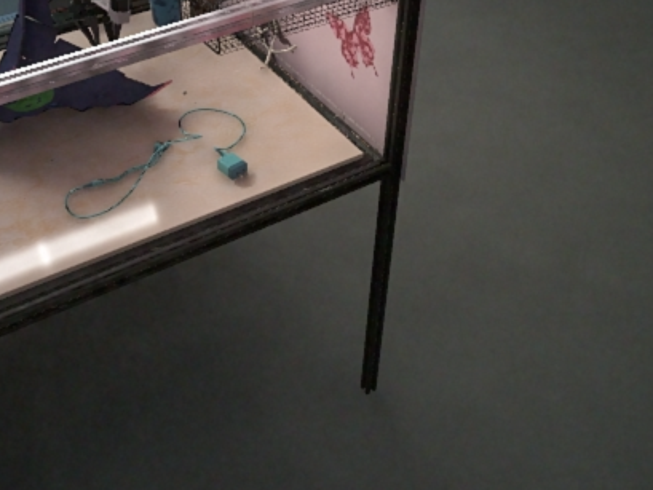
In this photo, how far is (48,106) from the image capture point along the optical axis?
2054mm

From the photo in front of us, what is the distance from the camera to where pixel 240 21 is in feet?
5.377

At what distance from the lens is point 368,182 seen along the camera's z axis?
2068 millimetres

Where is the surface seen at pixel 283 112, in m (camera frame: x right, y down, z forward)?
(-0.091, -0.280, 2.160)

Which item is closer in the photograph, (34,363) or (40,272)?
(40,272)

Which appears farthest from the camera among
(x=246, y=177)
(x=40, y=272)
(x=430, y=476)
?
(x=430, y=476)

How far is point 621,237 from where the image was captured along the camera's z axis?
307.4 centimetres

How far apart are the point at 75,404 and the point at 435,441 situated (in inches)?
34.58

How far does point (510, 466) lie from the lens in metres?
2.445

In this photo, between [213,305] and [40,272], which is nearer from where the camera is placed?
[40,272]

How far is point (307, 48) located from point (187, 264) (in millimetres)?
871

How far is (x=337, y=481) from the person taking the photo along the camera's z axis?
7.856 ft

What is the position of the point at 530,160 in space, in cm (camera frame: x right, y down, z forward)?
(67.1, -27.8, 332.9)

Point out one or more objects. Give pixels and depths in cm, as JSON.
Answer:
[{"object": "teal charging cable", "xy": [158, 144], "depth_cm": 204.6}]

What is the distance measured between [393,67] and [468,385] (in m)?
1.003

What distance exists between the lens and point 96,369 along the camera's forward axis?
260.5cm

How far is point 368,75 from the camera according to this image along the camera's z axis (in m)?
2.093

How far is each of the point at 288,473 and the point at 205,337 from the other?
0.473m
